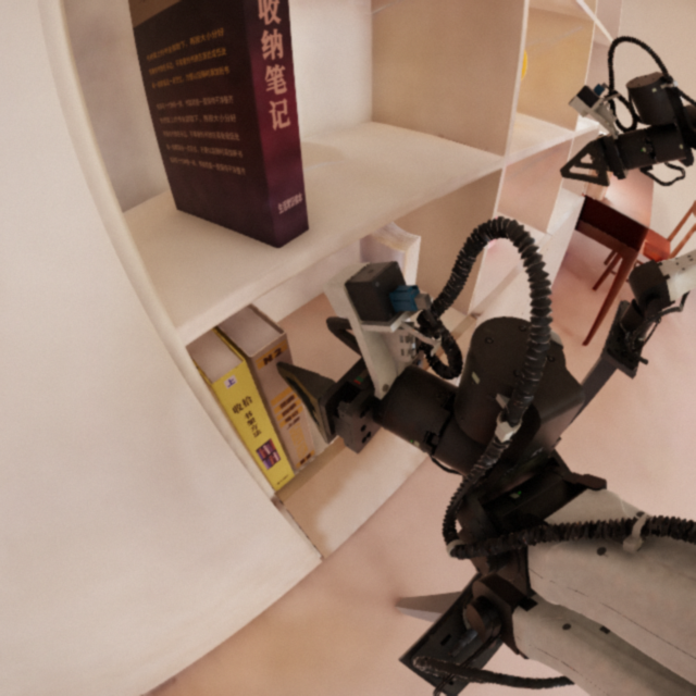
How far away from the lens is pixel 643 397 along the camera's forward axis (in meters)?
1.367

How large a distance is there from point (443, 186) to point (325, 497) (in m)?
0.534

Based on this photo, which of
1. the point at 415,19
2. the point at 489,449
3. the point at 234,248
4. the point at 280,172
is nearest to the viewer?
the point at 489,449

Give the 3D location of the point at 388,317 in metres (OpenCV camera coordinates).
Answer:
(0.025, -0.019, 0.212)

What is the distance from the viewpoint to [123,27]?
21.5 cm

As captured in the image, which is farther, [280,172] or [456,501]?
[280,172]

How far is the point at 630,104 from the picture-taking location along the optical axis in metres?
0.299

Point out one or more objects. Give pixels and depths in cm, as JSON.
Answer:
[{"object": "dark purple book", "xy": [230, 52], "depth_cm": 16.4}]

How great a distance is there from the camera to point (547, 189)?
844mm

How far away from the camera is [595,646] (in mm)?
112

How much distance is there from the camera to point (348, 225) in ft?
0.970

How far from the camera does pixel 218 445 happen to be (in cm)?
29.3

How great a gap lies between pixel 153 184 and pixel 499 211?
3.301 feet

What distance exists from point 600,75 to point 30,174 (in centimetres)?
159.2

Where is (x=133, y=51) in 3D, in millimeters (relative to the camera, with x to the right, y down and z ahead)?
(-243, -335, 244)

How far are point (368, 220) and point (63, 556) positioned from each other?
416 millimetres

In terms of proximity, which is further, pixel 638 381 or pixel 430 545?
pixel 638 381

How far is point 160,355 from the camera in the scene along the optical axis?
0.199 m
